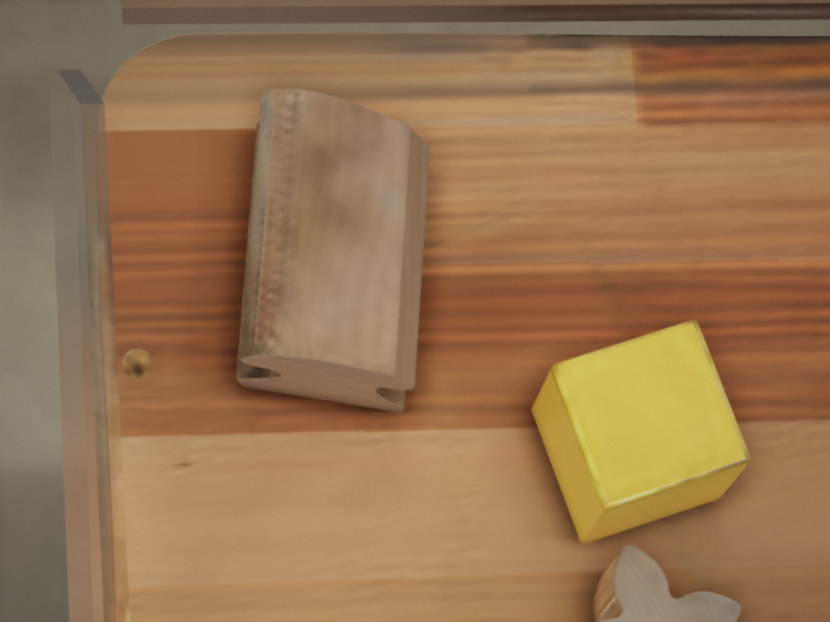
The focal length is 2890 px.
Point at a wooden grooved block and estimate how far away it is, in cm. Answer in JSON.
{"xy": [309, 219], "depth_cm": 52.5}
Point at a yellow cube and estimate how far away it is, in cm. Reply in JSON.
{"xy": [669, 427], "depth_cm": 52.1}
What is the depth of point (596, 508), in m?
0.521
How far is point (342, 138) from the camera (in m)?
0.530
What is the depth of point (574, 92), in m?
0.570
